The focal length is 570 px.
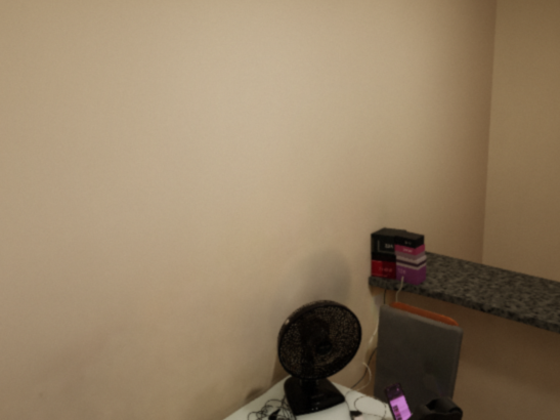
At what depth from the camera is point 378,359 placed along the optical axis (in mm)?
2846

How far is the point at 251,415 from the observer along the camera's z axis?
2356 mm

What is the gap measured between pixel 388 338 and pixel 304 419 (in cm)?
68.7

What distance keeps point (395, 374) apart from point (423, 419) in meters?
1.159

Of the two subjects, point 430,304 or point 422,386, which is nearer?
point 422,386

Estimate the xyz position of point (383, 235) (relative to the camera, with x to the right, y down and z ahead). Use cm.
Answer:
(53.5, 13.1, 293.2)

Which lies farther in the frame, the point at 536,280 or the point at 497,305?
the point at 536,280

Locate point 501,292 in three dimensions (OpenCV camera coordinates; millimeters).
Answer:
(1085, 406, 2745)

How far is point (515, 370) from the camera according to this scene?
9.354 ft

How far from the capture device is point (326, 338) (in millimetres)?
2264

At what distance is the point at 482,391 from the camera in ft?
9.897

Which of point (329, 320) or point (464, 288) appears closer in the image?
point (329, 320)

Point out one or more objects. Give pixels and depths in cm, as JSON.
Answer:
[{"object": "black red carton", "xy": [384, 243], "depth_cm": 294.0}, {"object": "black desk fan", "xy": [329, 331], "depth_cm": 221.2}, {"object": "purple carton", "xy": [404, 265], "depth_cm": 290.1}, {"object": "phone", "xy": [393, 391], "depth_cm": 216.4}]

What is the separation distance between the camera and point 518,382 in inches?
112.41

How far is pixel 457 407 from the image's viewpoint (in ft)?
5.475

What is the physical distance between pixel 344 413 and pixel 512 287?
110.6 cm

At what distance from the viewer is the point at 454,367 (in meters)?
2.566

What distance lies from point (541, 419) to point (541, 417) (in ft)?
0.039
